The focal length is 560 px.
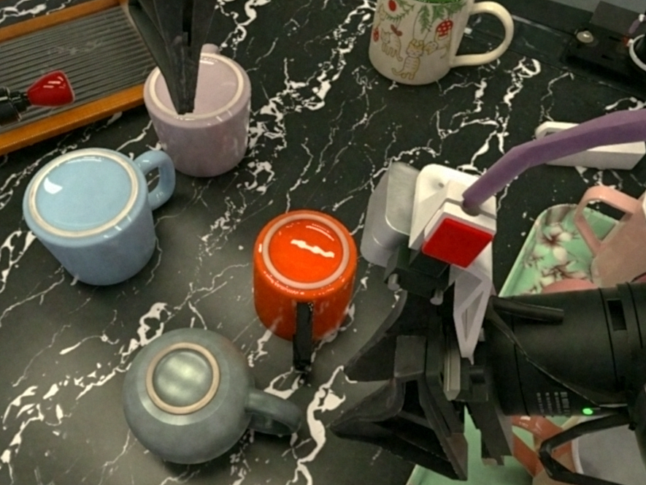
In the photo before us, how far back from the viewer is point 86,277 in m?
0.495

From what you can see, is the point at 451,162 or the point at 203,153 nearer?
the point at 203,153

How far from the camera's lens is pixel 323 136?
2.056 feet

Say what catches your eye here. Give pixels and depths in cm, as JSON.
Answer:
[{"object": "blue mug", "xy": [75, 210], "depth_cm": 45.6}, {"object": "orange mug", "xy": [312, 284], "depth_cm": 42.9}, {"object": "grey mug", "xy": [174, 399], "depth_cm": 37.7}, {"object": "cream mug", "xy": [414, 3], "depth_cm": 58.8}]

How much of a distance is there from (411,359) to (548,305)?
0.231ft

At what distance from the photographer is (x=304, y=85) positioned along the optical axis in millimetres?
667

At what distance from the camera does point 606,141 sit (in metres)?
0.138

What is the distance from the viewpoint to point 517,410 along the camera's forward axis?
26.3 centimetres

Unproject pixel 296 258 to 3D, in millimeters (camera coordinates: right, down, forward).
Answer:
(-22, 13, 449)

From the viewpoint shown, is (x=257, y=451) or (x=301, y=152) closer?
(x=257, y=451)

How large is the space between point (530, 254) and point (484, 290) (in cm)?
37.0

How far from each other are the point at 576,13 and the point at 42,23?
2.234 feet

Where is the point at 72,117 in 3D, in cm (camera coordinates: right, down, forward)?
(-26.8, -13.4, 58.1)

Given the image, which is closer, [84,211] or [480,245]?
[480,245]

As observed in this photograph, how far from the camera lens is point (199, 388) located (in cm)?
38.4

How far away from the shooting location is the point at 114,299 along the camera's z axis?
0.504 m

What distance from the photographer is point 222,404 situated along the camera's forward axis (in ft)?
1.248

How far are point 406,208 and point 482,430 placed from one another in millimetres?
115
